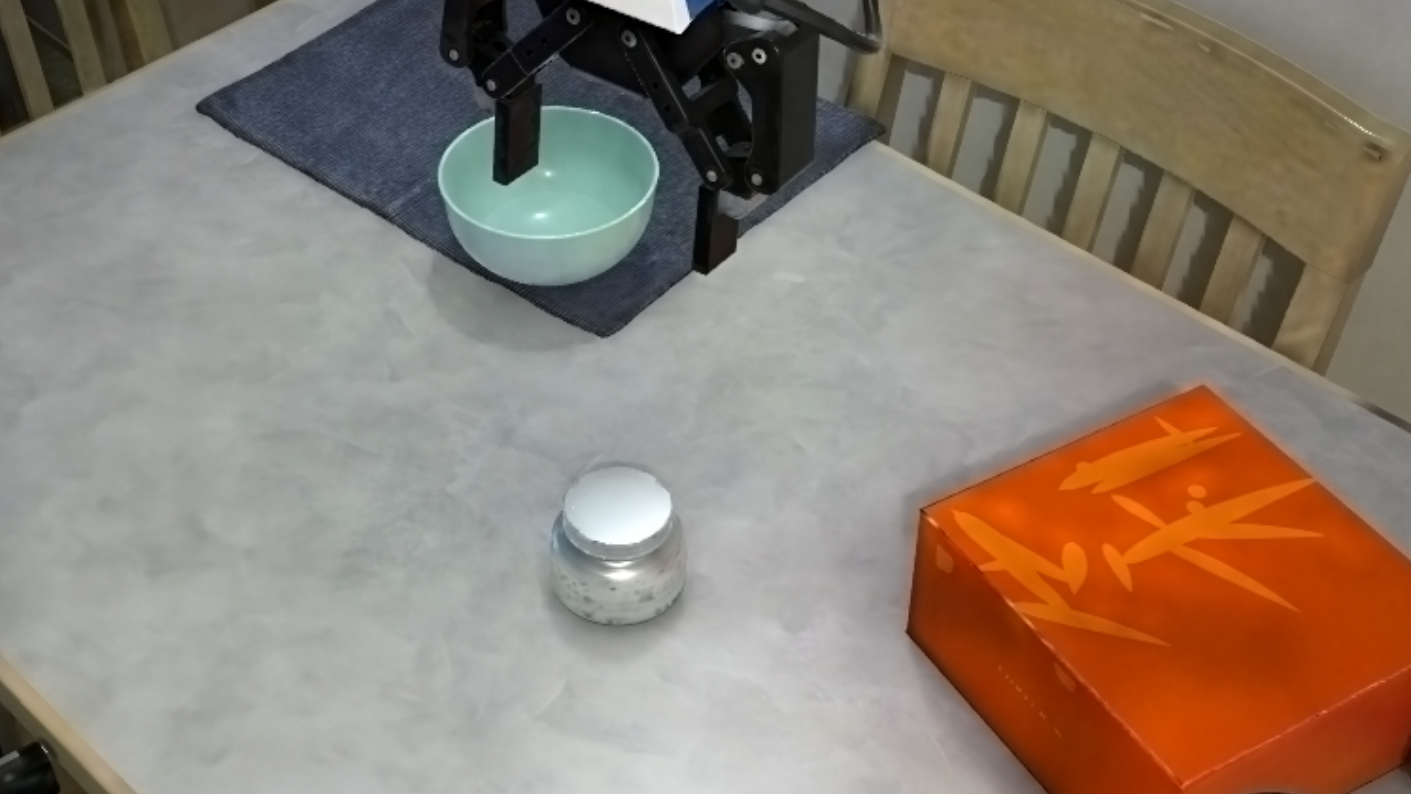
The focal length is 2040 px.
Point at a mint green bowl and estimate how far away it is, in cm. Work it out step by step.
Location: (603, 157)
Endpoints: (442, 195), (653, 195)
Span in the image = 653 − 442 = 211 px
True span ≈ 14.8 cm
Depth = focal length × true span / span in the image = 2040 × 14.8 / 211 = 143.1 cm
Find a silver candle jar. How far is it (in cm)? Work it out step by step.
Location: (658, 585)
Endpoints: (551, 568), (685, 566)
Span in the image = √((685 − 551)² + (568 − 566)²) = 134 px
True span ≈ 7.7 cm
Depth = focal length × true span / span in the image = 2040 × 7.7 / 134 = 117.2 cm
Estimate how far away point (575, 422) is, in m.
1.315
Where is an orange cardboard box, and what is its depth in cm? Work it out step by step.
Location: (1172, 552)
Endpoints: (1040, 786), (1351, 510)
Span in the image = √((1351 − 1040)² + (786 − 510)²) = 416 px
True span ≈ 22.2 cm
Depth = focal length × true span / span in the image = 2040 × 22.2 / 416 = 108.9 cm
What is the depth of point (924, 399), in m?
1.319
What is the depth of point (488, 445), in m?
1.302
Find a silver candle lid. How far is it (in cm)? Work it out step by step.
Location: (612, 530)
Endpoints: (563, 513), (672, 513)
Span in the image = 672 − 563 = 109 px
True span ≈ 6.2 cm
Depth = focal length × true span / span in the image = 2040 × 6.2 / 109 = 116.0 cm
